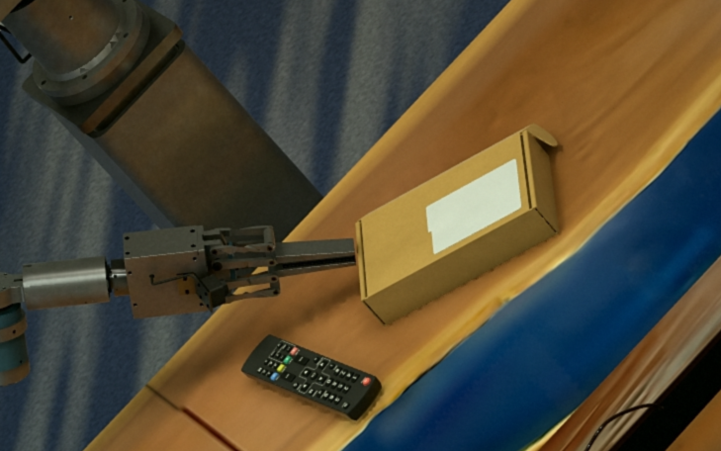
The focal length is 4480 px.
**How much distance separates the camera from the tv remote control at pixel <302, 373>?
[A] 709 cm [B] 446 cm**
B

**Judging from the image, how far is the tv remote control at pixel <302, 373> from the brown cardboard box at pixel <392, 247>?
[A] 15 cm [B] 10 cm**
A

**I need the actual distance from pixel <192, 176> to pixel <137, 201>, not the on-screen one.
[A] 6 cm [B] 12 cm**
B

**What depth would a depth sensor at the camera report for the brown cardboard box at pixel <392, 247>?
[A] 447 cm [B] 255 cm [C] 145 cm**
A

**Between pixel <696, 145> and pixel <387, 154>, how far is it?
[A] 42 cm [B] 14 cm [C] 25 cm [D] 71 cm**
A

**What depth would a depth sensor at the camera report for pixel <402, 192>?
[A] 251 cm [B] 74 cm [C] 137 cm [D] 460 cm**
D

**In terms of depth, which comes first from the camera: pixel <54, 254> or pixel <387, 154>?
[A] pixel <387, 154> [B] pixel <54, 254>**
A

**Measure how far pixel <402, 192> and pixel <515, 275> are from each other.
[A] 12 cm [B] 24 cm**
B

